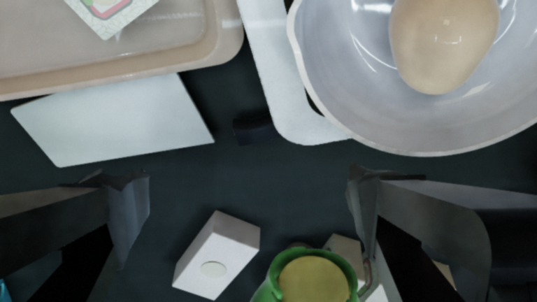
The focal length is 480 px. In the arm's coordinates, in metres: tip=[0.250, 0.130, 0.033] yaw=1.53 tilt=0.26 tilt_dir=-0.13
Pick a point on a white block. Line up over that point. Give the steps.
White block: at (205, 261)
Where the gripper would land: (259, 46)
Gap right in the picture ≈ -0.039 m
Gap up in the picture ≈ -0.175 m
Picture right, in the arm's axes = (cos(yaw), sin(yaw)) = (cos(1.53), sin(1.53)) = (0.041, 0.999)
Picture up, in the arm's axes = (-sin(yaw), cos(yaw)) = (-0.999, 0.041)
Move = gap right * picture right + gap up * picture up = -0.039 * (0.041, 0.999) + (-0.175) * (-0.999, 0.041) = (0.173, -0.046) m
New position = tip + move = (0.250, 0.130) + (0.173, -0.046) = (0.423, 0.084) m
Length of the move = sqrt(0.173^2 + (-0.046)^2) = 0.179 m
Lined up already (within 0.02 m)? 0.179 >= 0.02, so no
